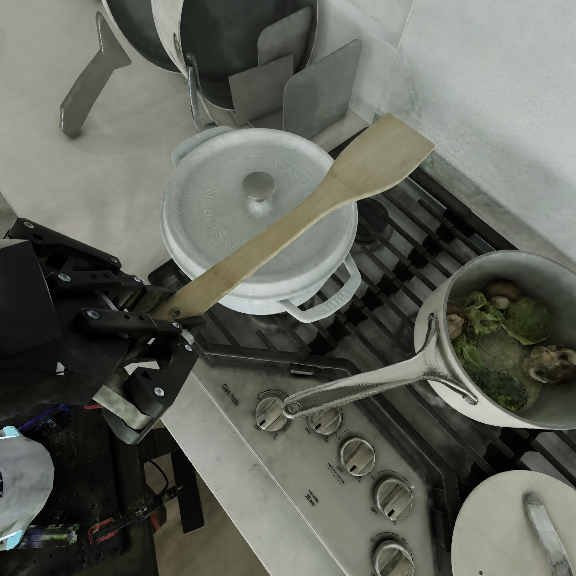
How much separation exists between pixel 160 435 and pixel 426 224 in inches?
37.17

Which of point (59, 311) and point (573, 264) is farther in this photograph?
point (573, 264)

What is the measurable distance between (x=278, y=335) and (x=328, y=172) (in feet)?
0.970

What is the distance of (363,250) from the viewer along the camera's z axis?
51.9cm

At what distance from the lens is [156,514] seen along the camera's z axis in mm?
658

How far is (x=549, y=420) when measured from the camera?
0.373 meters

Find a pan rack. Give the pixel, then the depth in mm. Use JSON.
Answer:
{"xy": [285, 95], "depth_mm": 519}

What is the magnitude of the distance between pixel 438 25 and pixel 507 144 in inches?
7.73

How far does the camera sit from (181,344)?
0.638 feet

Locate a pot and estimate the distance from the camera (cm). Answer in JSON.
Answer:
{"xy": [264, 308], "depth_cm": 41.0}

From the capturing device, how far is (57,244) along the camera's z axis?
7.35 inches

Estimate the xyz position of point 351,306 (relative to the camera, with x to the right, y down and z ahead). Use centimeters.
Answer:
(9.6, 2.7, 50.0)

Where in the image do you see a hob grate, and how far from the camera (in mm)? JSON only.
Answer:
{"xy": [458, 207], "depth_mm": 554}

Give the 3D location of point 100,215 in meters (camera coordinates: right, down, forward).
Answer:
(-0.327, -0.127, 0.574)

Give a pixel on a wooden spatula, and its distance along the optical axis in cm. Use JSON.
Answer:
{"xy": [353, 170], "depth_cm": 30.2}

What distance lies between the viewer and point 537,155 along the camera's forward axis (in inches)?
18.58

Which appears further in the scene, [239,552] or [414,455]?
[239,552]

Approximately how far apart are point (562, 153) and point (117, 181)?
2.294ft

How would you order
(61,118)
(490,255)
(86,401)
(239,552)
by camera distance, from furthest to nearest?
(239,552)
(61,118)
(490,255)
(86,401)

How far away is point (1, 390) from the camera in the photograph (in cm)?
11.2

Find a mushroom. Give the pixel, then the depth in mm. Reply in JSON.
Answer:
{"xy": [568, 365], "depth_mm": 393}

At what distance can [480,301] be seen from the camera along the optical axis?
44.6 cm
